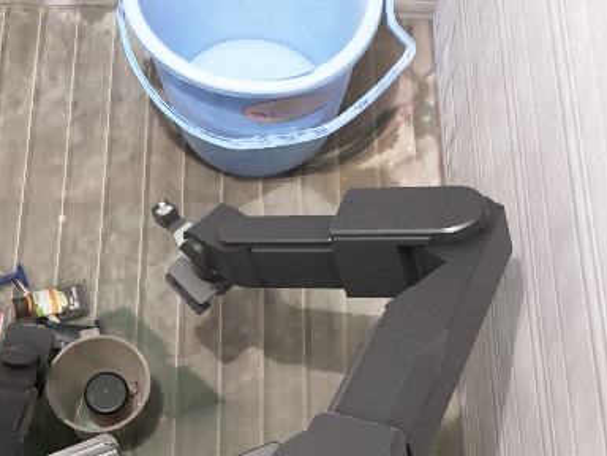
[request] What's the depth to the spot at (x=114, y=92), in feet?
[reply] 6.5 feet
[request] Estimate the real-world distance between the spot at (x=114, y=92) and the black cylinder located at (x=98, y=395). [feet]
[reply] 1.9 feet
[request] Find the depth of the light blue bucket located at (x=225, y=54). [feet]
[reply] 6.6 feet
